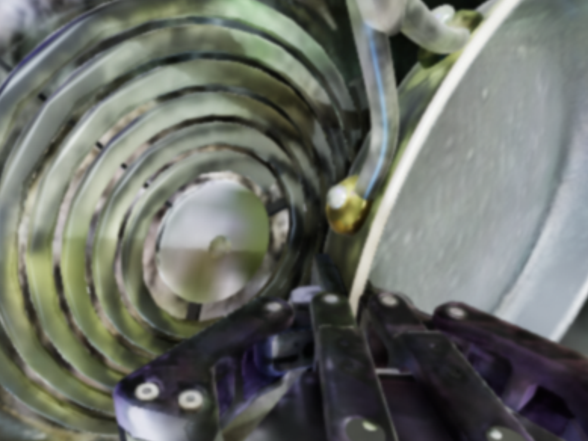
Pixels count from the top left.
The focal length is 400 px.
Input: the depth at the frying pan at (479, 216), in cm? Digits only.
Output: 26.2
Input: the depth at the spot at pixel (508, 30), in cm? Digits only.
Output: 21.6
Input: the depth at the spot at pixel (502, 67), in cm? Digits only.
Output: 22.3
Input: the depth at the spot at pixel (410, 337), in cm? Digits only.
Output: 10.2
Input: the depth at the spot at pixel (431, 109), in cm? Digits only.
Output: 13.0
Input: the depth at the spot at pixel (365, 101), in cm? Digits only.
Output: 18.1
